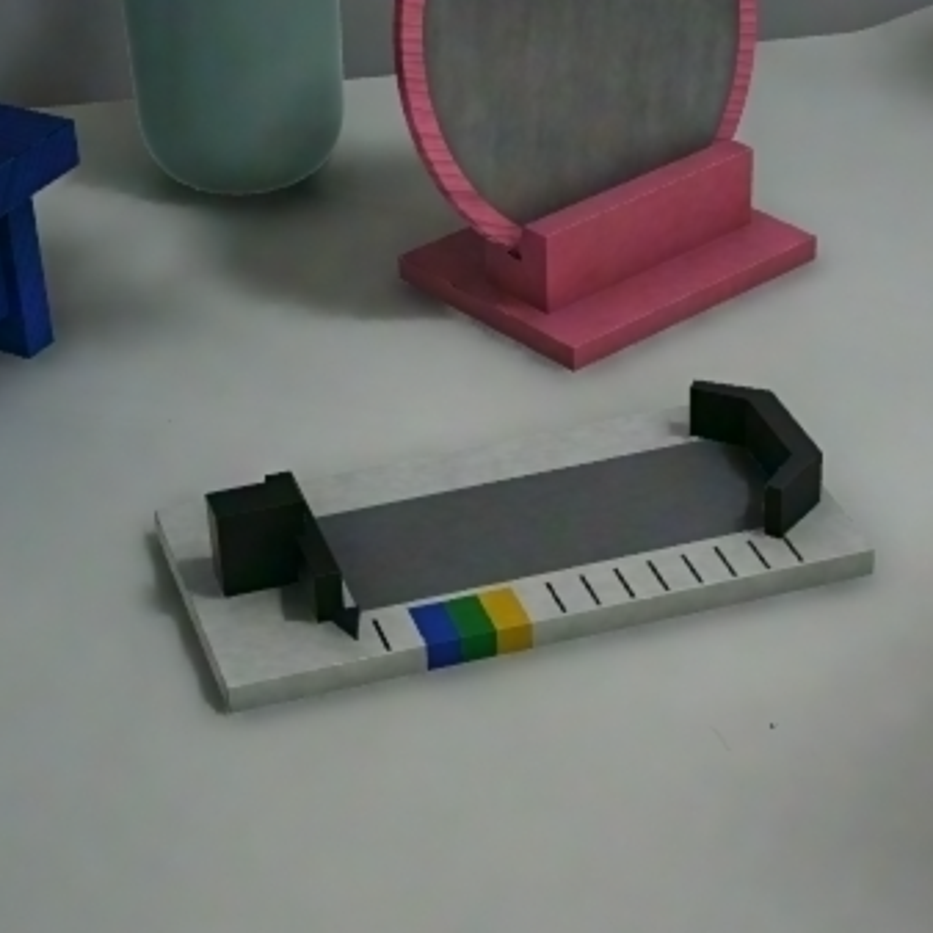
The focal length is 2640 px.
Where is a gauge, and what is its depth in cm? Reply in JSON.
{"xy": [547, 523], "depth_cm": 68.2}
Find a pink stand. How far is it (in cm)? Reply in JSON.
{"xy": [592, 291], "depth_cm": 78.0}
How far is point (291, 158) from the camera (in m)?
0.85
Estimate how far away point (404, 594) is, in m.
0.66
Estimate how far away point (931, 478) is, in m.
0.71
